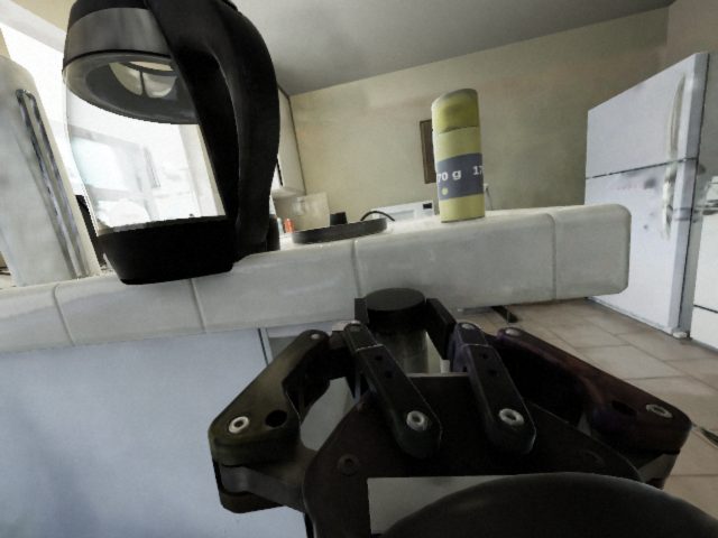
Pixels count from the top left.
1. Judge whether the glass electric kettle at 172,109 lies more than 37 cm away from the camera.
Nope.
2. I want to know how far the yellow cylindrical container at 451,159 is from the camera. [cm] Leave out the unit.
30.3
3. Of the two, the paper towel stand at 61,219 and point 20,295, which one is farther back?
paper towel stand at 61,219
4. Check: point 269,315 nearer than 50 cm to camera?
Yep.
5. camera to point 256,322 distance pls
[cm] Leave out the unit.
23.4
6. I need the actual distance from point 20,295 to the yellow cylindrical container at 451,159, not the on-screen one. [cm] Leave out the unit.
48.6
